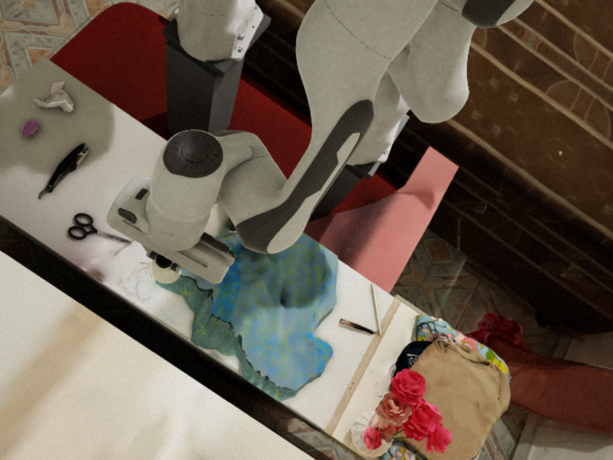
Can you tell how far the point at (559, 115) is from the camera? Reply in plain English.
It's about 1.66 metres away.

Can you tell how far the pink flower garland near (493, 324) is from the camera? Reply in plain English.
It's about 2.18 metres away.

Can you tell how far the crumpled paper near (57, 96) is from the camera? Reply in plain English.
It's about 1.05 metres away.

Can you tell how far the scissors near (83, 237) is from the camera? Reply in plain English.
It's about 1.00 metres away.

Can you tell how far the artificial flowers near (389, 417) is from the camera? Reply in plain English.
It's about 0.85 metres away.

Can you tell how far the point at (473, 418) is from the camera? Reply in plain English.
It's about 1.01 metres away.

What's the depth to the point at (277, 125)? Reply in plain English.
It's 1.69 metres away.

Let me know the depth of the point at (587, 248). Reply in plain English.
The point at (587, 248) sits about 1.63 metres away.

